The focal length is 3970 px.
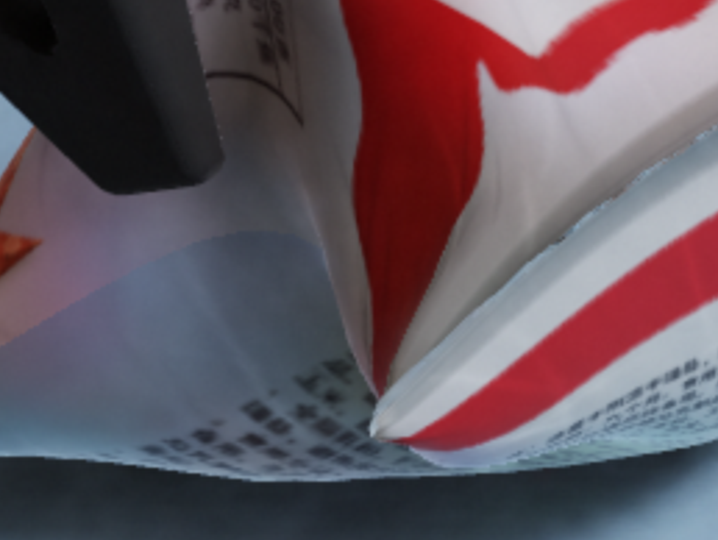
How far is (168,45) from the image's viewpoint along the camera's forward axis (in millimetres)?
309

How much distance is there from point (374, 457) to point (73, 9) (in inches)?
2.78

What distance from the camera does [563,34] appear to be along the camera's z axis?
1.026 feet

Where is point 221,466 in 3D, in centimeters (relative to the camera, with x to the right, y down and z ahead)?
(-1.3, 1.8, 36.7)

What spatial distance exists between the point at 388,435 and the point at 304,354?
0.165ft

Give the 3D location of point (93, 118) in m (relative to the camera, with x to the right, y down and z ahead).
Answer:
(-0.021, -0.012, 0.319)

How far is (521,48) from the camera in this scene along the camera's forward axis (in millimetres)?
312

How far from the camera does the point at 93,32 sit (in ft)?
1.014

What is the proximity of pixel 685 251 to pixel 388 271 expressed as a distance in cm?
2.4

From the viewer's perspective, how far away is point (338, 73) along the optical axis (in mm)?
324

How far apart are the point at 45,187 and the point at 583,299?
0.064 m

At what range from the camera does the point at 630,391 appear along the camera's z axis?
0.323m

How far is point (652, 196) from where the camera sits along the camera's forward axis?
0.310 meters

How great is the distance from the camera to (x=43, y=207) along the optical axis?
356 millimetres

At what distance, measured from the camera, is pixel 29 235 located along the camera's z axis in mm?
358

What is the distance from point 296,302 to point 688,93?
5.4 centimetres

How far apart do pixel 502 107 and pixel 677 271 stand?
2.0cm

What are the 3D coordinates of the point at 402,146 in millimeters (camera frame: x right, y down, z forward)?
(3, -10, 319)
